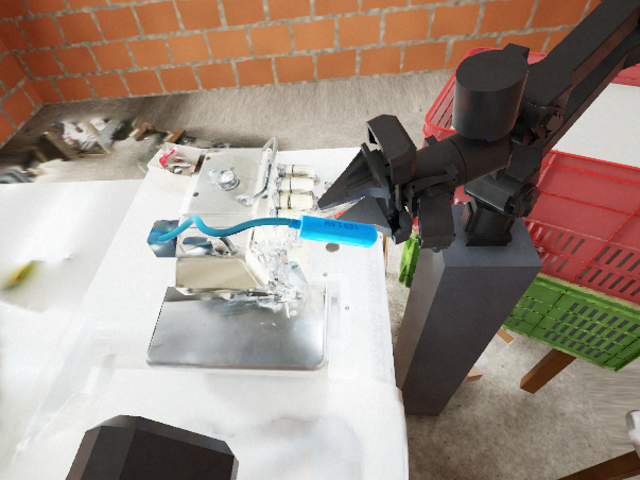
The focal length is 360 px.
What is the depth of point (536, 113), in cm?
35.2
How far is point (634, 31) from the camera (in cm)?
45.1
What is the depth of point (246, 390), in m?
0.488
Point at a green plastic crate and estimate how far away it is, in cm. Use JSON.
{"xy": [583, 330], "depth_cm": 83.3}
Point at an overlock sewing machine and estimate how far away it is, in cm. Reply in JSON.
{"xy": [241, 275], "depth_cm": 39.3}
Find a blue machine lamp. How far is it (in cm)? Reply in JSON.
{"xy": [356, 238], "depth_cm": 35.5}
